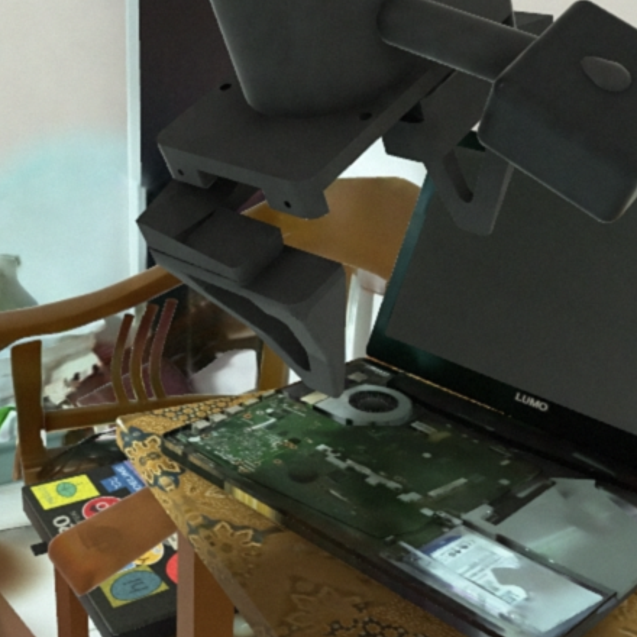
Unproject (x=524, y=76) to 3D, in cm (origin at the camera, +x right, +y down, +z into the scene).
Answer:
(4.9, -5.7, 24.2)

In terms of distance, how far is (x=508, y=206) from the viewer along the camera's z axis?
919 millimetres

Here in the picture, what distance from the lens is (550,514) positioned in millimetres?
744

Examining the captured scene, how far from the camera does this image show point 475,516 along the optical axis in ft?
2.416

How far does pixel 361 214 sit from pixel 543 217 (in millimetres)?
487

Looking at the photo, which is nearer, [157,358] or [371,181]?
[371,181]

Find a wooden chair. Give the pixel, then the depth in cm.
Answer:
(29, 448), 151.4 cm

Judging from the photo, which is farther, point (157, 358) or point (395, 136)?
point (157, 358)

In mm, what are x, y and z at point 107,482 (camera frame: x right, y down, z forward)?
(-293, 229, 1392)

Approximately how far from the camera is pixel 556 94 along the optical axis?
24.0 cm

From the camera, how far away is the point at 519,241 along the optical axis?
0.907 meters

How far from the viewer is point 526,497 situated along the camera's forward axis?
77.5 centimetres

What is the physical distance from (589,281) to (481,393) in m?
0.136

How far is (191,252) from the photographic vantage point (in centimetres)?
29.6

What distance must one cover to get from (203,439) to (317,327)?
1.800 feet

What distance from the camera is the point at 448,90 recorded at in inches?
11.75

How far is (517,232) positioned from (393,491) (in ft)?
0.920

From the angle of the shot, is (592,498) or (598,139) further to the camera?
(592,498)
